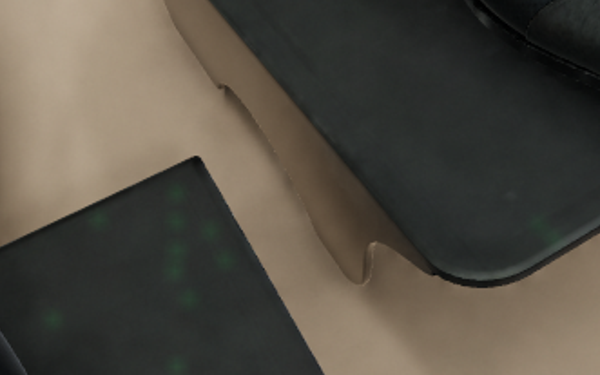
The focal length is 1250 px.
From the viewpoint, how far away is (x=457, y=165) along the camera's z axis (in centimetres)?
35.5

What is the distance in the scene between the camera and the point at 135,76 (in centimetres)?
52.9

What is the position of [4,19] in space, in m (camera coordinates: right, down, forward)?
(-0.127, -0.072, 0.552)

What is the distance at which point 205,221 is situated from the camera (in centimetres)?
40.5

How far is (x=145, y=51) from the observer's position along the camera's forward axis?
53.5cm

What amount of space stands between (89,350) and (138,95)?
0.552 feet

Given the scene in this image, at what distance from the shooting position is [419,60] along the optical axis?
1.270ft

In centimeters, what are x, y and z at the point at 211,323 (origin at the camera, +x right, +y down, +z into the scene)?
(-2.6, 4.1, 37.7)

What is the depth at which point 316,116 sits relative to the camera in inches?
15.01

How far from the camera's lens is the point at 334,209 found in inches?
16.54

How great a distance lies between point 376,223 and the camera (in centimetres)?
37.2

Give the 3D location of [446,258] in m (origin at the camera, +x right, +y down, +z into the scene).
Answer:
(0.039, 0.019, 0.334)

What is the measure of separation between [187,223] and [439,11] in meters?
0.106

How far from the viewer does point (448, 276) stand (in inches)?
13.08
